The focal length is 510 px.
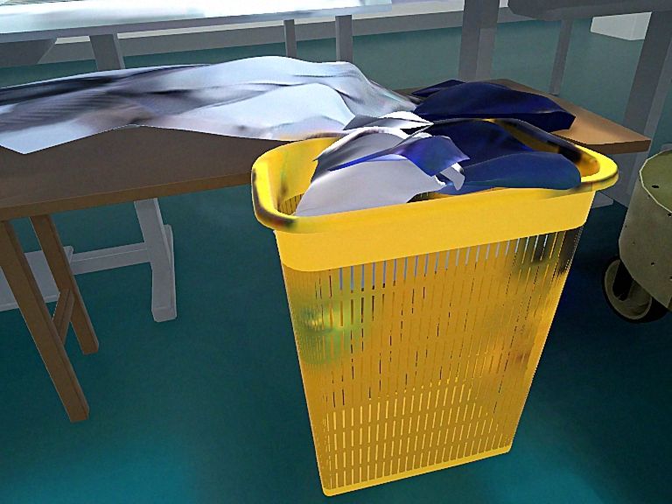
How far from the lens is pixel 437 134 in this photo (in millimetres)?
758

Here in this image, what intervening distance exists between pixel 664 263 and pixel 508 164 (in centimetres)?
52.3

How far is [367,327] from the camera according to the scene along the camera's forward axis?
2.092 ft

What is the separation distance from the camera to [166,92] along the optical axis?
2.393 feet

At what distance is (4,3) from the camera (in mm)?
866

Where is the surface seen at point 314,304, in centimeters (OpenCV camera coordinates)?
(-2.5, 6.0, 59.6)

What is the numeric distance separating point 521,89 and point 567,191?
1.708 feet

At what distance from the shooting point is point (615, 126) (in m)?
0.812

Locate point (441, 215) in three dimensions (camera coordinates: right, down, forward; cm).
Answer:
(11.6, -4.0, 56.5)

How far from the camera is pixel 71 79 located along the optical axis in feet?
2.698

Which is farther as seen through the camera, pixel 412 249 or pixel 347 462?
pixel 347 462

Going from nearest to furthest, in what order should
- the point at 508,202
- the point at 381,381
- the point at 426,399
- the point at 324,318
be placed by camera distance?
1. the point at 508,202
2. the point at 324,318
3. the point at 381,381
4. the point at 426,399

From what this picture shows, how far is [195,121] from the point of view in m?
0.674

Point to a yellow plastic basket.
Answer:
[364,434]

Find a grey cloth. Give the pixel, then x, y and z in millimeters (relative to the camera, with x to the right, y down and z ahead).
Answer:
(70,112), at (-345, -181, 669)

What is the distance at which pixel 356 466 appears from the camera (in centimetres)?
80.6

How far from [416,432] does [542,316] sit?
10.39 inches

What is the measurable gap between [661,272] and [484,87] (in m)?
0.456

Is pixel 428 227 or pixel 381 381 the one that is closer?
pixel 428 227
